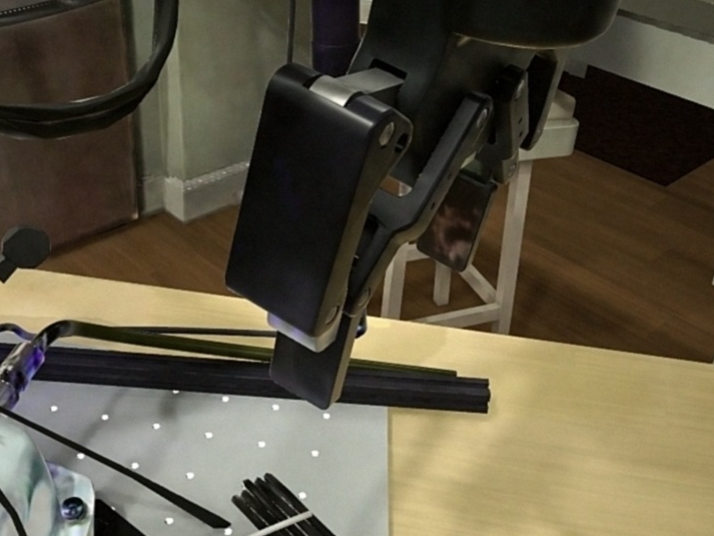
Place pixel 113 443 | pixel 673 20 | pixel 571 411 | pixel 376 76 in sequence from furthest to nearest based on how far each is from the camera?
pixel 673 20 > pixel 571 411 > pixel 113 443 > pixel 376 76

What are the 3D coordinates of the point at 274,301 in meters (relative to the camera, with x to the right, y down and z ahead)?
(-0.020, 0.008, 0.203)

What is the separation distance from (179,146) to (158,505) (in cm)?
173.3

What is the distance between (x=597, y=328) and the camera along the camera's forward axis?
205.6 centimetres

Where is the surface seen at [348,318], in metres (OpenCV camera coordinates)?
(-0.002, 0.014, 0.230)

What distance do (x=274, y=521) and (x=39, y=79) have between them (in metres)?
1.61

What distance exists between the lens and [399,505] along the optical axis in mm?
598

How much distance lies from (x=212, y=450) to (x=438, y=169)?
1.458 feet

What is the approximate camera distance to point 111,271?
2107 mm

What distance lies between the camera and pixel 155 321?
0.76 meters

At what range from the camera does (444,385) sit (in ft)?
2.18

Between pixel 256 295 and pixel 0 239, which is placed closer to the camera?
pixel 256 295

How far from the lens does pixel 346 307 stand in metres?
0.22

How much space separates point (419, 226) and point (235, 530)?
0.39 m

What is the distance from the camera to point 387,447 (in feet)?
2.06

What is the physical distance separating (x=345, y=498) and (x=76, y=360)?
23.7 cm

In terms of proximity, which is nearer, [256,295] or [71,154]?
[256,295]

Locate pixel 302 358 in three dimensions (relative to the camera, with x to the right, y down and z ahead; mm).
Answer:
(-16, 26, 246)

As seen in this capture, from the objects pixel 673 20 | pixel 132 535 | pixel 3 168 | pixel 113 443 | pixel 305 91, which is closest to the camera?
pixel 305 91

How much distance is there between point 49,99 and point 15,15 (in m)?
0.24

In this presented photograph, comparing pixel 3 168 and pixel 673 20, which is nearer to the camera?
pixel 673 20

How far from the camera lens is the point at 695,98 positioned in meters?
1.17

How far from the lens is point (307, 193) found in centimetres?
18.7
